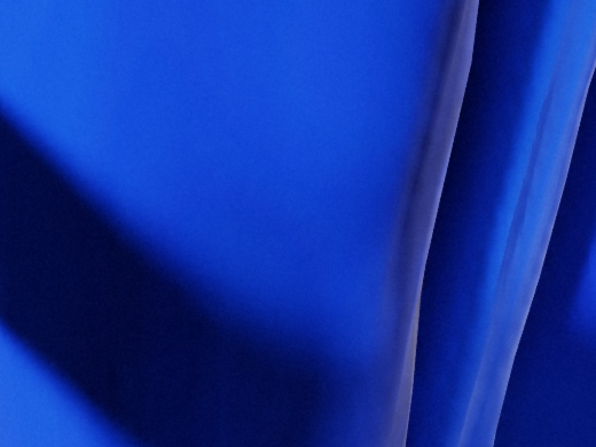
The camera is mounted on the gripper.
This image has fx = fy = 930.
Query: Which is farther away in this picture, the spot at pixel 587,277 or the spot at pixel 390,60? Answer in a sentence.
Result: The spot at pixel 587,277 sits farther back.
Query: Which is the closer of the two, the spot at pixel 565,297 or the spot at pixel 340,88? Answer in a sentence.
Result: The spot at pixel 340,88 is nearer the lens.
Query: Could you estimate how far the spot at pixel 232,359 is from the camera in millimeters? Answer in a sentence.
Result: The depth is 95 mm.
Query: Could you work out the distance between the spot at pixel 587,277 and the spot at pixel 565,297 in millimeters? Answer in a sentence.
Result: My estimate is 6 mm.
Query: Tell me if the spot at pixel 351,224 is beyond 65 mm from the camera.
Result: Yes
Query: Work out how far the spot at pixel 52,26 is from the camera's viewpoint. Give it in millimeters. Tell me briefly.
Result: Roughly 83 mm from the viewpoint.
